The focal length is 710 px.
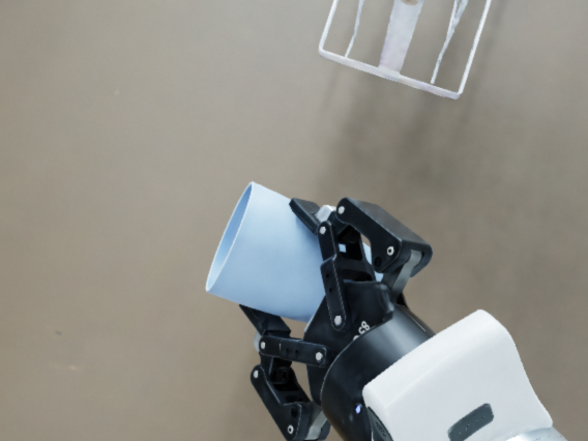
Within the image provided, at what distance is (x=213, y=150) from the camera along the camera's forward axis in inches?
27.16

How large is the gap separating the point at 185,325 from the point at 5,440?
0.637 ft

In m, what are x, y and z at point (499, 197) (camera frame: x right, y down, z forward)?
(0.200, -0.023, 0.686)

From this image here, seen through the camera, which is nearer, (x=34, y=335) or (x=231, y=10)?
(x=34, y=335)

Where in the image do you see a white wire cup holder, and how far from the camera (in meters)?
(393, 46), 0.553 meters

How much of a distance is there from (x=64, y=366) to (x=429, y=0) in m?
0.505

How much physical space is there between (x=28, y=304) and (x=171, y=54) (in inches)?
10.96

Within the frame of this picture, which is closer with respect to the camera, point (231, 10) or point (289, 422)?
point (289, 422)

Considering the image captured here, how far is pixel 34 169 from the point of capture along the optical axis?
0.684 metres

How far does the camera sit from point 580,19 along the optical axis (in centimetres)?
71.2

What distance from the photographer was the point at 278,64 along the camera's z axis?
0.702m

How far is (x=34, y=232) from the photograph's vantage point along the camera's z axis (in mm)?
676

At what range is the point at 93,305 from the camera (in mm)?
668

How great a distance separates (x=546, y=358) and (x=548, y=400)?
39 millimetres

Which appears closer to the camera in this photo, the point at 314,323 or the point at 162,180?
the point at 314,323

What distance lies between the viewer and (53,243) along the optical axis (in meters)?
0.675

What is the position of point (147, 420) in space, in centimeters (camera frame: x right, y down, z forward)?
(-13.6, 18.6, 65.4)

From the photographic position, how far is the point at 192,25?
2.318 feet
